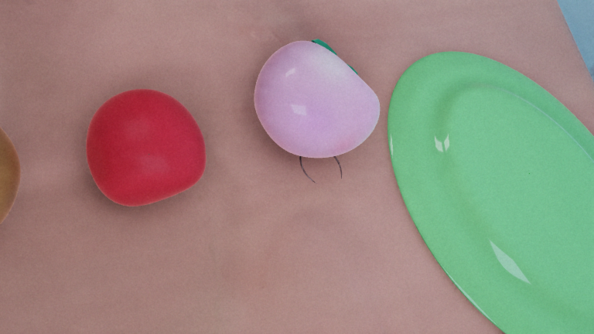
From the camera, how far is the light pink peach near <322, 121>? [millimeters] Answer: 234
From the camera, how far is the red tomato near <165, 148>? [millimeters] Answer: 205
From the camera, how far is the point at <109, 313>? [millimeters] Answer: 223
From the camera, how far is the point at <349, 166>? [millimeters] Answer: 284
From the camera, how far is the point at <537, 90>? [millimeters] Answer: 341
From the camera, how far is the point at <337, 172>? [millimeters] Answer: 281
